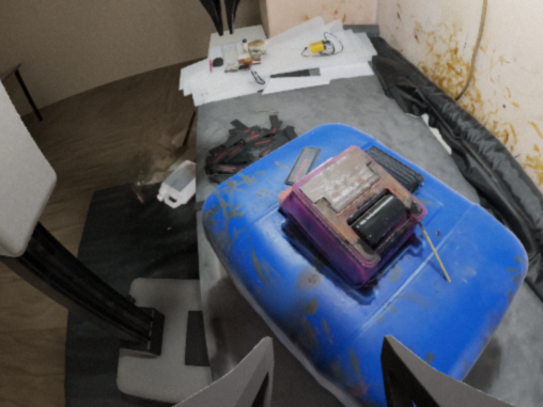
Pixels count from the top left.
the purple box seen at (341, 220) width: 9.9 centimeters
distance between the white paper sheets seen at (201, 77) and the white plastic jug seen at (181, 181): 70.3 centimeters
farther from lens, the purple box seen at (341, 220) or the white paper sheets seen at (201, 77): the white paper sheets
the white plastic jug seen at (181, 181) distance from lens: 146.2 centimeters
